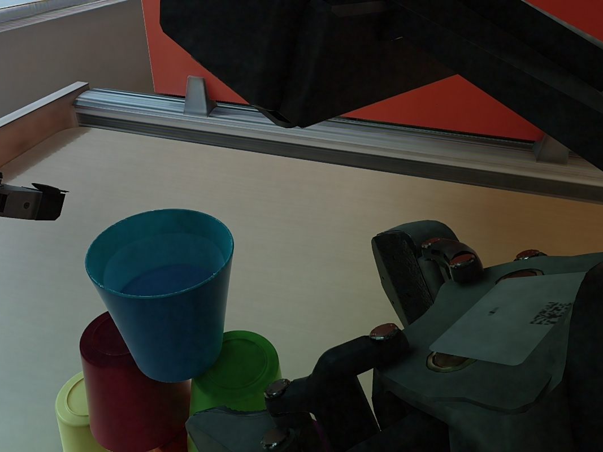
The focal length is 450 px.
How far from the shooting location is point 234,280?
576mm

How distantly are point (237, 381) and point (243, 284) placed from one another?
0.31m

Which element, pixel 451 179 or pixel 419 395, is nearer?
pixel 419 395

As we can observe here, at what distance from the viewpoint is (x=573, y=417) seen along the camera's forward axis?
8.0 cm

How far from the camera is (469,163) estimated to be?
0.81 m

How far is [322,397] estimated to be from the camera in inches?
4.41

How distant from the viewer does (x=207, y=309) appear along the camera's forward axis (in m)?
0.23

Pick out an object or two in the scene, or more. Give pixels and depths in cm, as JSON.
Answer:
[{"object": "blue plastic cup", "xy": [153, 269], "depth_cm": 28.0}]

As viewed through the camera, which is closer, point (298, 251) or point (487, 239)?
point (298, 251)

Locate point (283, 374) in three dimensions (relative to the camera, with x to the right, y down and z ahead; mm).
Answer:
(-19, 154, 463)

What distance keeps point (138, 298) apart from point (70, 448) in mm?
215

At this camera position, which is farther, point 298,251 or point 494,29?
point 298,251

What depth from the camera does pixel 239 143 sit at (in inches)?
35.22

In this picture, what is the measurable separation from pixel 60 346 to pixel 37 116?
561 millimetres

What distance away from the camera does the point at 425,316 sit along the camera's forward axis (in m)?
0.13

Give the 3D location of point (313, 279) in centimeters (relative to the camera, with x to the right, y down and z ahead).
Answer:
(1.6, 7.0, 58.3)

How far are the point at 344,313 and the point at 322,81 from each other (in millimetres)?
488

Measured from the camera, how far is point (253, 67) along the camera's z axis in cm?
7.0
